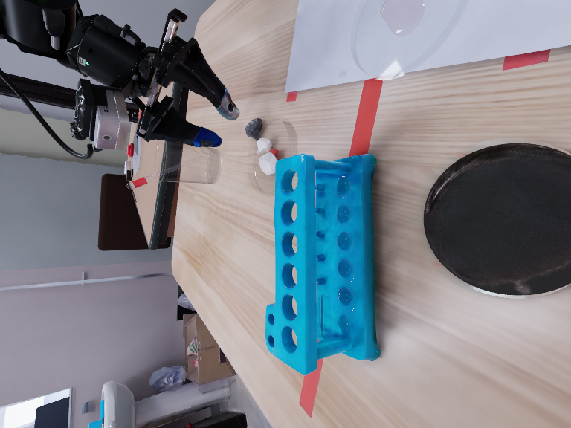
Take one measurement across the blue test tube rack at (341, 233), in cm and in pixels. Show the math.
Physical span ≈ 14.5 cm
Opposite edges: (319, 159), (323, 358)
Apparent span = sqrt((323 - 319)^2 + (358 - 159)^2) = 199 px
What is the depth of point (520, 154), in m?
0.151
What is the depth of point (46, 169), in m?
1.526
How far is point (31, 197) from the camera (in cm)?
151.9
